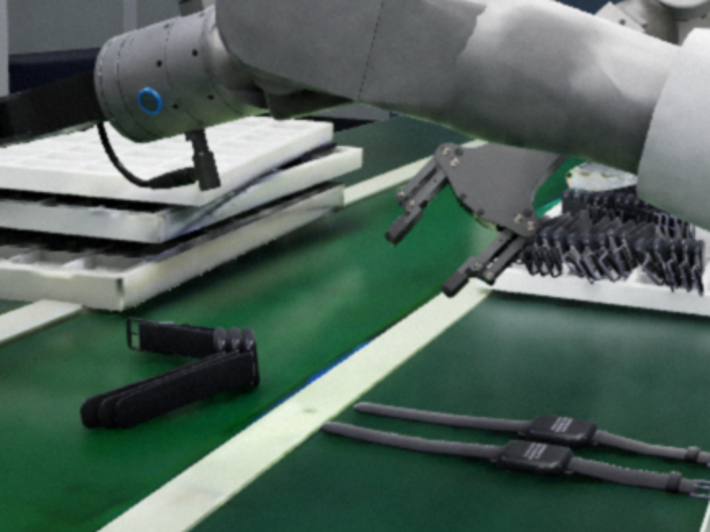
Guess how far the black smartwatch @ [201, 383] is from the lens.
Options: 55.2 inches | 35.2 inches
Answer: 35.2 inches
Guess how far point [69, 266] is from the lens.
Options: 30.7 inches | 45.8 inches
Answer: 45.8 inches
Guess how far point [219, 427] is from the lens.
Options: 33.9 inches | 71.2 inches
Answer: 33.9 inches
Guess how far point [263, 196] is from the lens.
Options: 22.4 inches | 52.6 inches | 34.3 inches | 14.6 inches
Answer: 52.6 inches
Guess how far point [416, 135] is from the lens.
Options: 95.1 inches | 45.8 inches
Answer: 95.1 inches
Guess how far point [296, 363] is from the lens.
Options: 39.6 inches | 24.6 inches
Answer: 39.6 inches
